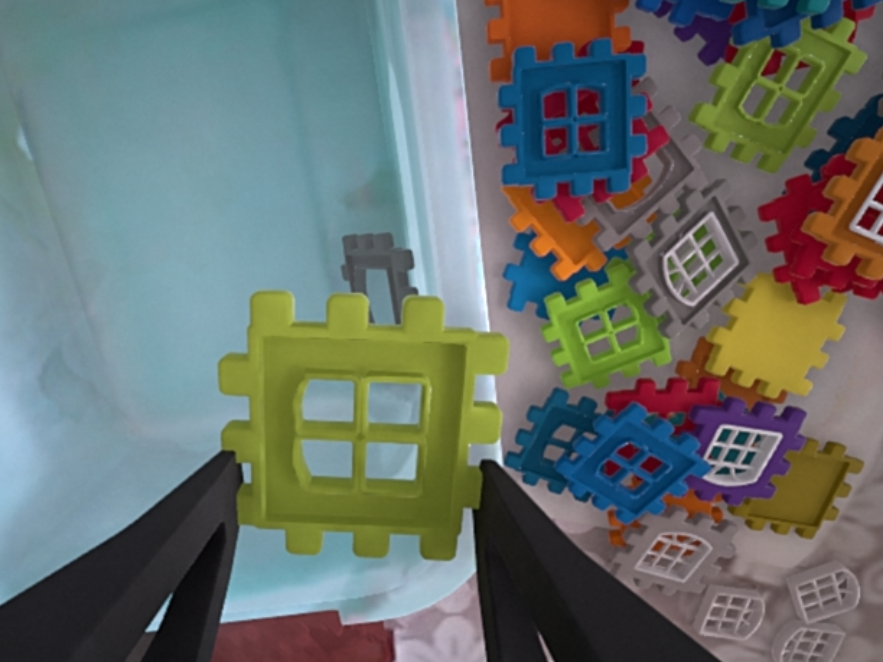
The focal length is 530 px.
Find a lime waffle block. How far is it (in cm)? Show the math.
Location: (292, 368)
Endpoints: (231, 419), (500, 430)
Size in the image = √((500 - 231)² + (430 - 419)²) = 269 px
Actual size ≈ 5.4 cm
Distance = focal length · actual size / size in the image = 530 · 5.4 / 269 = 10.6 cm
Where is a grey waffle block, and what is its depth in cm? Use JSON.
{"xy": [678, 524], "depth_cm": 26.9}
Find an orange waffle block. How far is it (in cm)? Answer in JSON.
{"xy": [876, 263], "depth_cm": 20.4}
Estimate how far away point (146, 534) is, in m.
0.07
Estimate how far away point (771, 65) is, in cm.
21.1
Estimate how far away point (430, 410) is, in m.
0.11
